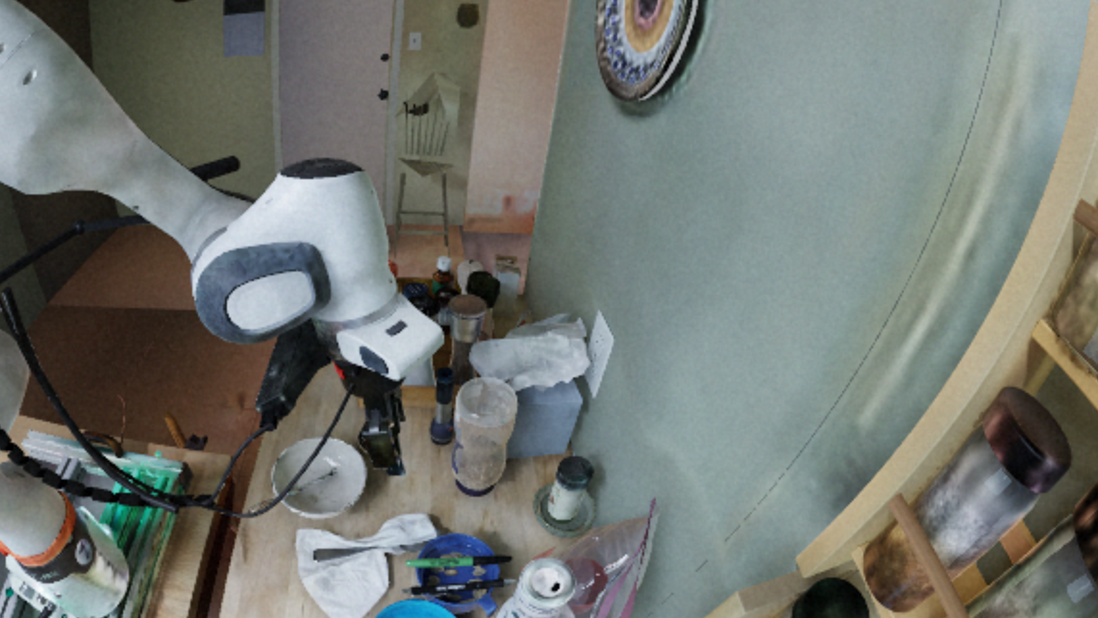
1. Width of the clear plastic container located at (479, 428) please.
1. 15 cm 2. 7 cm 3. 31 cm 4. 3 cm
2.
